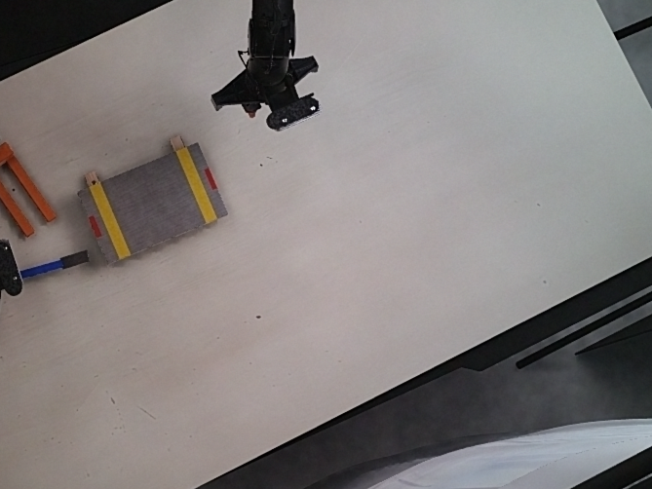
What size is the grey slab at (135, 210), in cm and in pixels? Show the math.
True size ≈ 20.1 cm
Edge pixels: (92, 228), (213, 178)
Size in the image = √((213 - 92)² + (228 - 178)²) = 131 px
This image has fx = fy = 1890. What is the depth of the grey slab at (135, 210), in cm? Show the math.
Distance from the camera = focal length × true size / size in the image = 1890 × 20.1 / 131 = 290.0 cm
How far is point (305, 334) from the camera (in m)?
2.931
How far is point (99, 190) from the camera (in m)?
2.880
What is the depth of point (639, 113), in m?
3.020
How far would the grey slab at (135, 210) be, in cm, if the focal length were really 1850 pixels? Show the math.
Distance from the camera = focal length × true size / size in the image = 1850 × 20.1 / 131 = 283.9 cm
